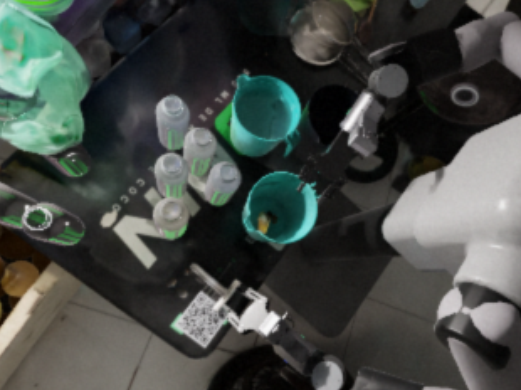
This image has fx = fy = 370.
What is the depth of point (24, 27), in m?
0.62
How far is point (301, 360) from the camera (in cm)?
69.3
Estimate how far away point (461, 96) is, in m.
1.06
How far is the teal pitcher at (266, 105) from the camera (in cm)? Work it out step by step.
True size ≈ 18.3 cm
Edges: (264, 154), (268, 76)
Size in the image = sqrt((268 - 264)^2 + (154 - 76)^2) = 78 px
Distance from the camera = focal length * true size / size in the image = 370 * 18.3 / 78 = 86.8 cm
